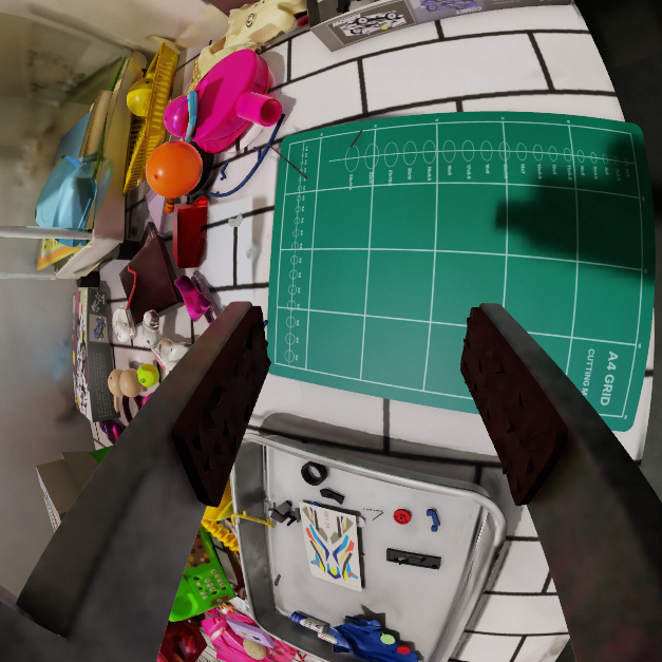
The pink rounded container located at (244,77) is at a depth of 248 mm.
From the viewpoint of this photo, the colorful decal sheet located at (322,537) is 284 mm away.
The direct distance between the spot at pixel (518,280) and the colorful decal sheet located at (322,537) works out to 285 mm.
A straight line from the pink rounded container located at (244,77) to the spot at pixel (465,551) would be 471 mm long.
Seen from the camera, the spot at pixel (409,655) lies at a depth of 245 mm.
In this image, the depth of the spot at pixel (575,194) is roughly 167 mm.
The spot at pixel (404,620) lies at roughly 254 mm from the camera.
